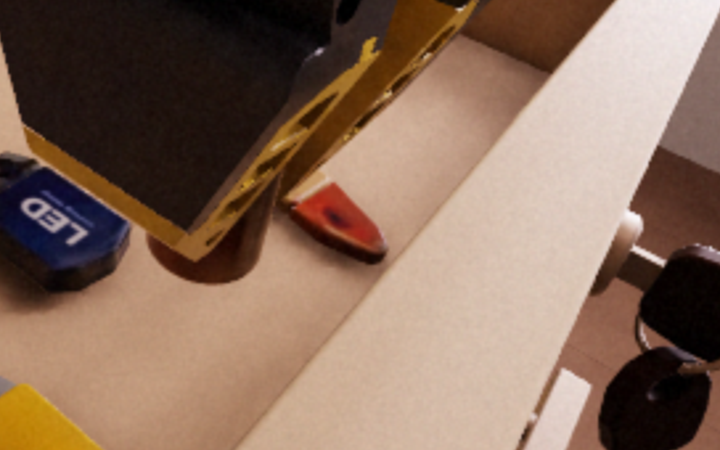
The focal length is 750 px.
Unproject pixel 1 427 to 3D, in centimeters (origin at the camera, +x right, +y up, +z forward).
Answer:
(-8.6, -4.9, 17.2)

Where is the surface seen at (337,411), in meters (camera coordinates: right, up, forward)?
(-0.002, -0.016, 0.067)

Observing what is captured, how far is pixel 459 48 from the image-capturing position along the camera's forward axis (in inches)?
15.71

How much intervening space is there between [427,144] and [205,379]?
157 millimetres

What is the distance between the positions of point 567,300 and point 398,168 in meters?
0.220

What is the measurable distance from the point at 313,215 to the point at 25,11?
158 millimetres

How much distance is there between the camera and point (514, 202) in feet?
0.320

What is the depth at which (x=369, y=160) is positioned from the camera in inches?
11.92

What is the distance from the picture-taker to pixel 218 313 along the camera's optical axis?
0.223 m

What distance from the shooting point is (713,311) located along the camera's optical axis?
14.1 cm

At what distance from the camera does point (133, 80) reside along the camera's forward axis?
99 mm

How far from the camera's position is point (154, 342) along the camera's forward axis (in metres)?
0.209

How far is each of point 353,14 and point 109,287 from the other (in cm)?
15.3

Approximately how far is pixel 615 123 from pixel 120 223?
6.00 inches

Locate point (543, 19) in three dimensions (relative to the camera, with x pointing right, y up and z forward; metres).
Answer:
(0.091, 0.104, 0.389)

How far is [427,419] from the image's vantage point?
6.9 centimetres

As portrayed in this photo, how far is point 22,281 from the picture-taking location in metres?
0.210
